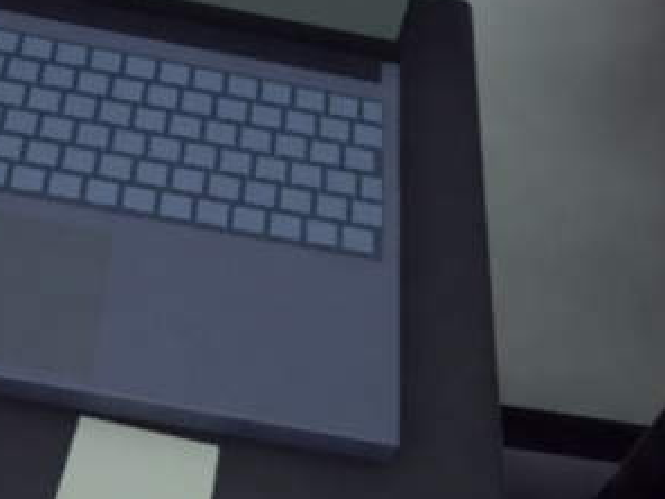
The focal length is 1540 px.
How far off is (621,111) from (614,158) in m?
0.054

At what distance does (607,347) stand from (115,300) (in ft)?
2.478

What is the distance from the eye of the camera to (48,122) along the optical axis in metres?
0.822

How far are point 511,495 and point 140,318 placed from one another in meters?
0.822

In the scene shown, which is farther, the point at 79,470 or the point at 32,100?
the point at 32,100

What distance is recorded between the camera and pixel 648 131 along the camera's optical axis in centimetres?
120.2

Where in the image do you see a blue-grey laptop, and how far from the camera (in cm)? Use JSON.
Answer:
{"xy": [192, 291], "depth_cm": 77.9}

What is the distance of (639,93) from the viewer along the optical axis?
46.03 inches

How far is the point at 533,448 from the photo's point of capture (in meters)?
1.546

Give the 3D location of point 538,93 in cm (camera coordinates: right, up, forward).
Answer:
(15.3, 11.7, 116.8)

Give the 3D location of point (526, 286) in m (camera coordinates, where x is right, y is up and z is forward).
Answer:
(0.167, -0.032, 1.356)

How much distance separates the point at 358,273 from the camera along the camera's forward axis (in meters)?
0.814

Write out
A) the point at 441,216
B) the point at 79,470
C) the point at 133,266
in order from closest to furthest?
1. the point at 79,470
2. the point at 133,266
3. the point at 441,216

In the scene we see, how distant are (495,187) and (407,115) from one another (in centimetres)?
34.3

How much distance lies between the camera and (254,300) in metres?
0.786

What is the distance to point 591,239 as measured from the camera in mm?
1305

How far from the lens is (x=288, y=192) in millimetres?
835
